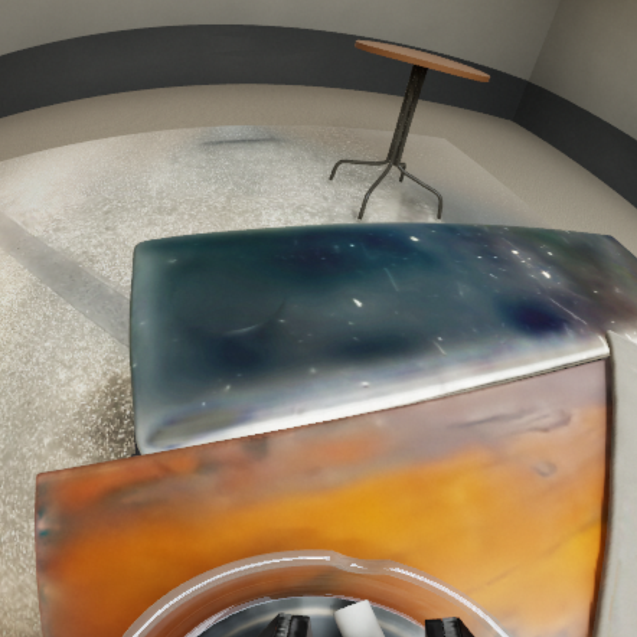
Q: How far off is the spot at (x=113, y=304) from whoever took this picture?
[1] 199.2 centimetres
[2] 73.7 centimetres
[3] 121.1 centimetres
[4] 327.6 centimetres
A: 3
Q: How far away does the spot at (x=606, y=322) sit from the point where this was shot?
[1] 16.5 centimetres
[2] 32.1 centimetres
[3] 62.6 centimetres
A: 3
Q: For this image, determine the depth of the spot at (x=342, y=516).
[1] 12.0 centimetres
[2] 17.4 centimetres
[3] 25.1 centimetres
[4] 36.3 centimetres
A: 1
